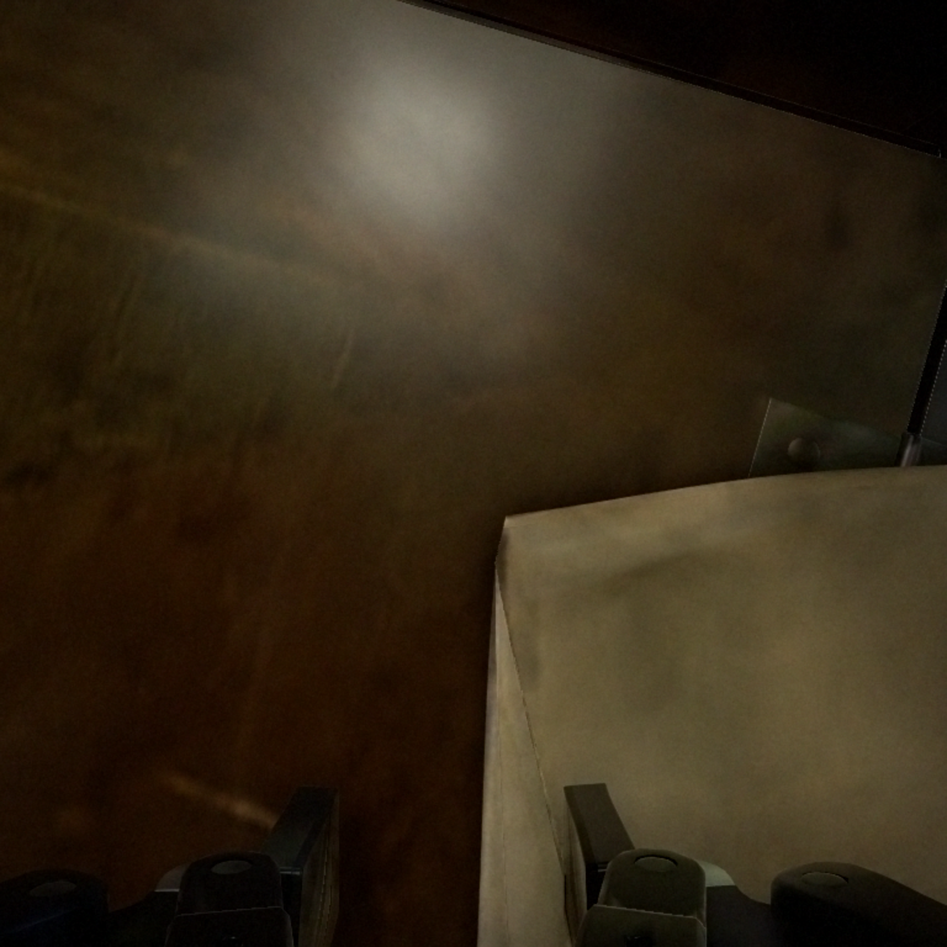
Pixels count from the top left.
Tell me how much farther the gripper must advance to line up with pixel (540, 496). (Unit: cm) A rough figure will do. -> Approximately 3 cm
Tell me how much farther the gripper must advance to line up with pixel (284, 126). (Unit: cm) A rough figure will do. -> Approximately 3 cm
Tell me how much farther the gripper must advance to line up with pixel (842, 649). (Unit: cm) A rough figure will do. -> Approximately 2 cm
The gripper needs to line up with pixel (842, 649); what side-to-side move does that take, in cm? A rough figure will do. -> Right 7 cm
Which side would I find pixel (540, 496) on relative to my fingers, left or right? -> Right
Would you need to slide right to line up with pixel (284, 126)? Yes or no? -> No
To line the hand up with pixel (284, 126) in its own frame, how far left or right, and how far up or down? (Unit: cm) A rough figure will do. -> Left 3 cm and up 13 cm
